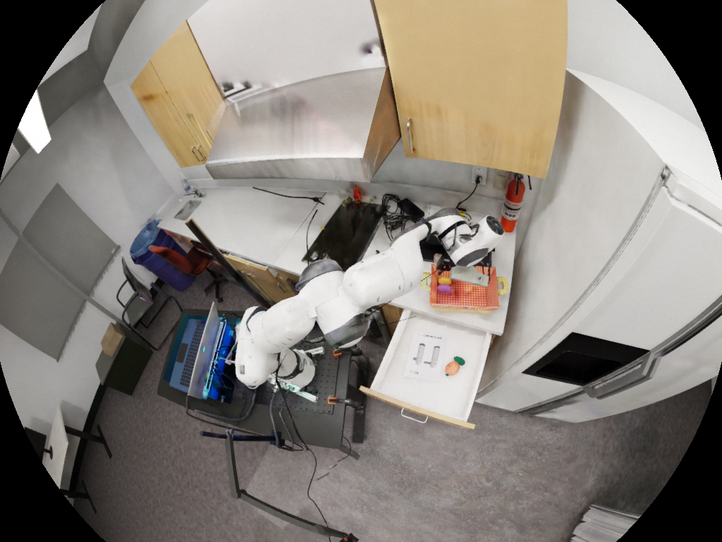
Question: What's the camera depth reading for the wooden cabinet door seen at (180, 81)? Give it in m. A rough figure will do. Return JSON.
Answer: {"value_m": 0.77}

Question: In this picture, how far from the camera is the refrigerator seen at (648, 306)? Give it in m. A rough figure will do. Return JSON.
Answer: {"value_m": 0.25}

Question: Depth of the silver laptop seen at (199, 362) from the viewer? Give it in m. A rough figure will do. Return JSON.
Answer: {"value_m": 0.84}

